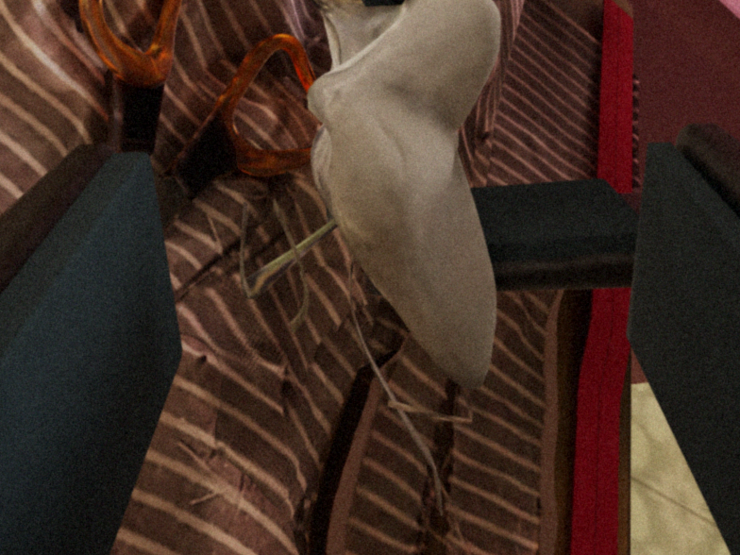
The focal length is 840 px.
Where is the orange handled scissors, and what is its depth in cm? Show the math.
Position in the image: (127, 124)
Opposite edges: (82, 26), (174, 45)
Span in the image = √((174 − 82)² + (45 − 26)²) = 94 px
True span ≈ 2.7 cm
Depth = focal length × true span / span in the image = 840 × 2.7 / 94 = 24.1 cm
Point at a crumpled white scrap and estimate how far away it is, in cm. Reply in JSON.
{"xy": [388, 176], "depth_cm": 8.3}
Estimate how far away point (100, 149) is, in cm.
7.3
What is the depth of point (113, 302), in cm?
6.3
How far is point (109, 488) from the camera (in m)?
0.06
